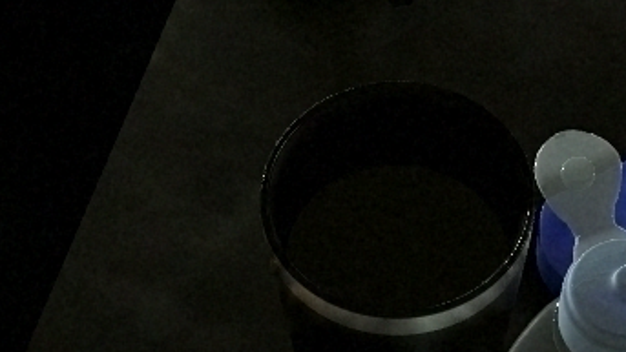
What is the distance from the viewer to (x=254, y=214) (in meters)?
0.71

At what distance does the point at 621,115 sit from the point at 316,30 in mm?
143

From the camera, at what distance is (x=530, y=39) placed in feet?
2.48

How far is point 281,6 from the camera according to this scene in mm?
772

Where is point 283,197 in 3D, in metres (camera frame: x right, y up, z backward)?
(-0.009, -0.007, -0.552)

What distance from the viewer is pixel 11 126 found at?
1078 millimetres

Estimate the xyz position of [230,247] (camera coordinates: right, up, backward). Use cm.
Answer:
(-3.4, -3.0, -70.7)

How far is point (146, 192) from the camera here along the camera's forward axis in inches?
28.46

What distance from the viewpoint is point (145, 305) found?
69.4 cm

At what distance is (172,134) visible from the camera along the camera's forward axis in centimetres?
73.8

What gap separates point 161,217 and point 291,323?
0.17 metres

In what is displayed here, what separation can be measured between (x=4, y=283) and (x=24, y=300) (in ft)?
0.14

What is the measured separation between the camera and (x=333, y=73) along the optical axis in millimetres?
751

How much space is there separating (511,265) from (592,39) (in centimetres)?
26.8
